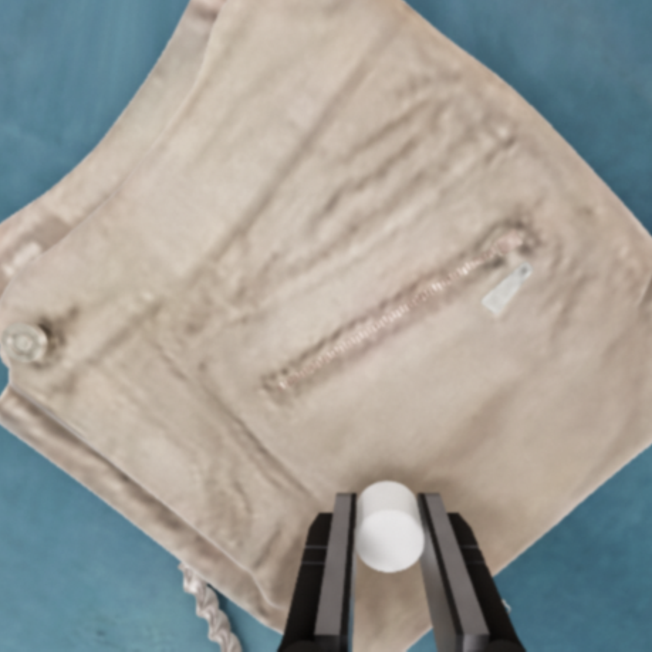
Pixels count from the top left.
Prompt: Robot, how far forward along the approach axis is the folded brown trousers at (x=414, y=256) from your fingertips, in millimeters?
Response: Around 28 mm to go.

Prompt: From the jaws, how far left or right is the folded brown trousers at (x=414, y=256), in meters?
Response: Should be 0.011 m to the right.

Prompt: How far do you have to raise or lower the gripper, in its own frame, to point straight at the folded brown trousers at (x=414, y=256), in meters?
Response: It's 0.088 m up in the gripper's frame.

